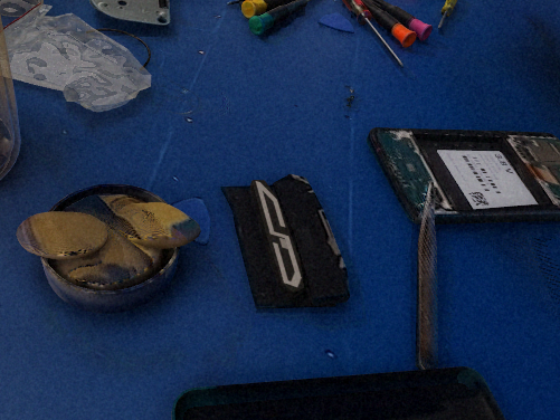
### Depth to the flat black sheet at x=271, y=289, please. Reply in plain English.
Estimated at 0.236 m.

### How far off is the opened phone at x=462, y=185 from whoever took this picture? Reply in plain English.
It's roughly 0.321 m from the lens.

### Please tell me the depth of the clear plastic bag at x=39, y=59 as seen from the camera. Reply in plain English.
I'd say 0.293 m.

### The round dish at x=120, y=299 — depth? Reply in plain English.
That's 0.202 m.

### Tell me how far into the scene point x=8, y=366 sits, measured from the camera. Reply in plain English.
That's 0.188 m.

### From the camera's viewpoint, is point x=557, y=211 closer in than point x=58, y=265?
no

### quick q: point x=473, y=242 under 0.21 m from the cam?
no

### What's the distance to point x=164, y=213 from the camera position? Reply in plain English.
It's about 0.213 m away.

